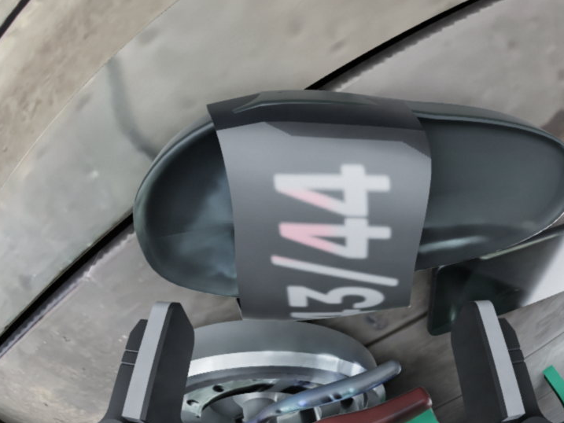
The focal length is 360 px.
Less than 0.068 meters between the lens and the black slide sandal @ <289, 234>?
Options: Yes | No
No
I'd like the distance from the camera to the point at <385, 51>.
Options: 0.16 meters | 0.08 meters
0.16 meters
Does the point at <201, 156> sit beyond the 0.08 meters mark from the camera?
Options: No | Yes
Yes
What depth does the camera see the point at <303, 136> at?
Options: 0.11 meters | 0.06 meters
0.11 meters
